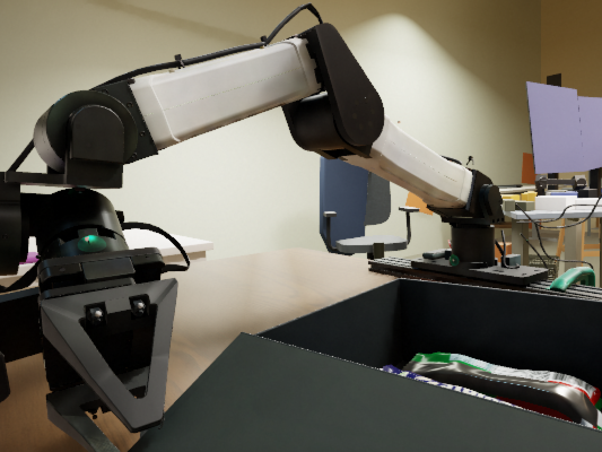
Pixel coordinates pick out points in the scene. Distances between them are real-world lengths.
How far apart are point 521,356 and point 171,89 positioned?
338mm

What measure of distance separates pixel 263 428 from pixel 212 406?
0.036 meters

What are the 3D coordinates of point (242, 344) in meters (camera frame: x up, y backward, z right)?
(-0.067, -0.255, -0.033)

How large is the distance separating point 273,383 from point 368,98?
324 mm

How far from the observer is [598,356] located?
295 millimetres

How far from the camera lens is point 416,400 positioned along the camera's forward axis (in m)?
0.180

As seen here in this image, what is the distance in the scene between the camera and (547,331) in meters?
0.316

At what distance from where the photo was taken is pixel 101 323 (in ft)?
0.784

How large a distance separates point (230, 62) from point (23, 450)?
32.6cm

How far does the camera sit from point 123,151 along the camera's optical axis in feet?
1.064

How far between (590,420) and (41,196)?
39.7cm

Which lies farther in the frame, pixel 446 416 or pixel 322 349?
pixel 322 349

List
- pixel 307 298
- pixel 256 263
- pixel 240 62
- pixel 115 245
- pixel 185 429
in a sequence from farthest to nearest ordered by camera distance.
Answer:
pixel 256 263, pixel 307 298, pixel 240 62, pixel 115 245, pixel 185 429

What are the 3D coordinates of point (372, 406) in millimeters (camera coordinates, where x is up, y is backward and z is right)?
(-76, -185, 30)

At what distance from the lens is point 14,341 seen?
0.884 feet

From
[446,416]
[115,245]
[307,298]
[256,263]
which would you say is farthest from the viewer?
[256,263]

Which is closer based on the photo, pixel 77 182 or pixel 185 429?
pixel 185 429

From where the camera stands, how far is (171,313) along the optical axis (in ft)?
0.813

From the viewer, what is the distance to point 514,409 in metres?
0.161

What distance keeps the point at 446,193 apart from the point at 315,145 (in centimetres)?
20.0

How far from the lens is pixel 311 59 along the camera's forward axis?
0.423 meters

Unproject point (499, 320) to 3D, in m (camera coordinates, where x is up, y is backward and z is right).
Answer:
(-0.073, -0.338, 0.154)

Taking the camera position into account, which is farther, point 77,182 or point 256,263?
point 256,263
